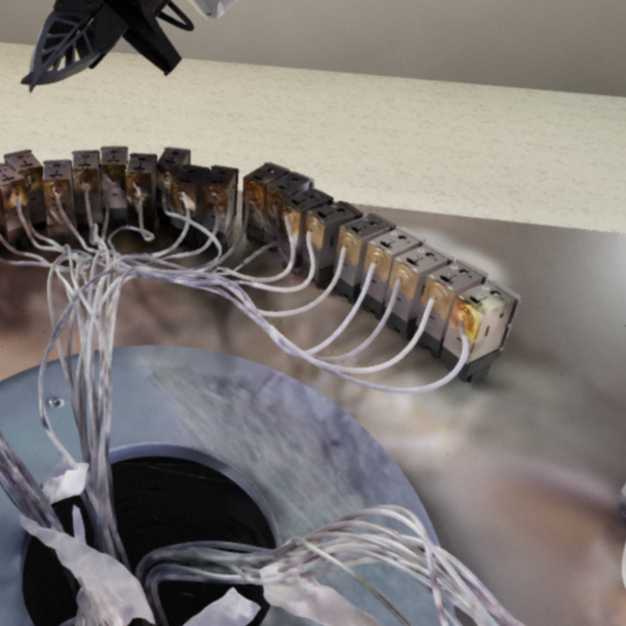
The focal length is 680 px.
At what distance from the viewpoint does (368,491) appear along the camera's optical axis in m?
0.400

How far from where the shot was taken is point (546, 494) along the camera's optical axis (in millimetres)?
434

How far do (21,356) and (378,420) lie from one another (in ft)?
0.808

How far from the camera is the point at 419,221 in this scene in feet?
2.201

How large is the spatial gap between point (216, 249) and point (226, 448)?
0.231 m

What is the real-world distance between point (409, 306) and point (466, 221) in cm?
21.4

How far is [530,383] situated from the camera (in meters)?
0.509

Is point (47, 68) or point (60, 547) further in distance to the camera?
point (47, 68)

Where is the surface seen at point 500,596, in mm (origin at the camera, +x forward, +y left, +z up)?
(379, -90, -139)

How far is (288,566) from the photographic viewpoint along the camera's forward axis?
0.291m

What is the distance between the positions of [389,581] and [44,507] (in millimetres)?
176

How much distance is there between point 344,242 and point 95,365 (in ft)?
0.666

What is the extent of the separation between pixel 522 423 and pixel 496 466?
46 millimetres

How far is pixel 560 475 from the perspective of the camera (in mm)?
447

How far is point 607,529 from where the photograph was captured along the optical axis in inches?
16.61

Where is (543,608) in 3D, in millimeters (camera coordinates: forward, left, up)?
(378, -110, -143)

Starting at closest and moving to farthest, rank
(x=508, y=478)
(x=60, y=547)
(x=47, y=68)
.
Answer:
(x=60, y=547), (x=508, y=478), (x=47, y=68)

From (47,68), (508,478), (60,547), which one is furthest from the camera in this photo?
(47,68)

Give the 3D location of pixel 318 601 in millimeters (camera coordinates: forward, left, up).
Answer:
(289, 0, -113)

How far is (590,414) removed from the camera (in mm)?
493

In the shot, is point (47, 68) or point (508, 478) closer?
point (508, 478)

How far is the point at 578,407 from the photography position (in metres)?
0.496
